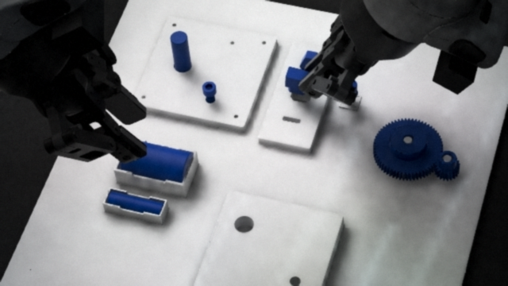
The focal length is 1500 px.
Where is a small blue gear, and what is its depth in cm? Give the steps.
Position in the image: (440, 165)
Edges: (447, 150), (447, 180)
Apparent size = 180 - 150 = 30 px
Physical size ≈ 2.7 cm
Depth = focal length · physical size / apparent size = 1500 · 2.7 / 30 = 135.0 cm
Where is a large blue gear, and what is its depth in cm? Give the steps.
Position in the image: (393, 148)
Edges: (373, 149), (442, 149)
Apparent size = 442 - 373 = 69 px
Physical size ≈ 6.2 cm
Depth = focal length · physical size / apparent size = 1500 · 6.2 / 69 = 134.8 cm
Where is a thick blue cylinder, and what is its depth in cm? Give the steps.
Position in the image: (166, 166)
Edges: (153, 178), (160, 145)
Apparent size = √((160 - 153)² + (178 - 145)²) = 34 px
Physical size ≈ 3.0 cm
Depth = focal length · physical size / apparent size = 1500 · 3.0 / 34 = 132.4 cm
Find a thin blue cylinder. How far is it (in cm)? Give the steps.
Position in the image: (137, 206)
Edges: (108, 197), (160, 210)
Apparent size = √((160 - 108)² + (210 - 197)²) = 54 px
Physical size ≈ 5.0 cm
Depth = focal length · physical size / apparent size = 1500 · 5.0 / 54 = 138.9 cm
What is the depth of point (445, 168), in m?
1.324
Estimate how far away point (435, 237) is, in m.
1.299
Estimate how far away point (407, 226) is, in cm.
130.8
